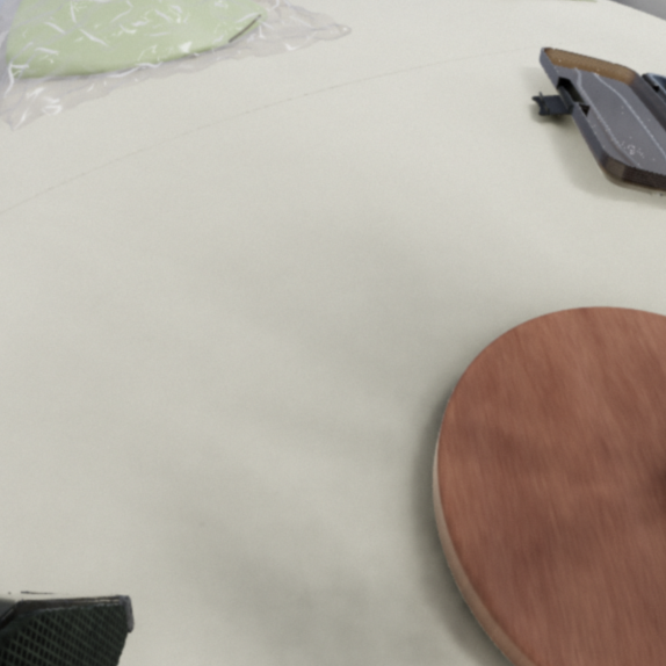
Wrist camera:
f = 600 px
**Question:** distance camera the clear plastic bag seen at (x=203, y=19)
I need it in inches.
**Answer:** Around 16.0 in.

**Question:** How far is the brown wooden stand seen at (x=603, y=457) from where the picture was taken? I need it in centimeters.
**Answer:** Around 14.6 cm.

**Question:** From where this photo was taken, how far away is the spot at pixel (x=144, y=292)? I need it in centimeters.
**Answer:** Around 21.5 cm.

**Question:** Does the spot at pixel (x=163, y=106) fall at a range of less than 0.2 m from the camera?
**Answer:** No.

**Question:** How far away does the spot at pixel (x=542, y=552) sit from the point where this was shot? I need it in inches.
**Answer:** Around 5.0 in.

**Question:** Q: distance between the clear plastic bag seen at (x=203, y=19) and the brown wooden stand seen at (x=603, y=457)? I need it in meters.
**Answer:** Around 0.415 m.

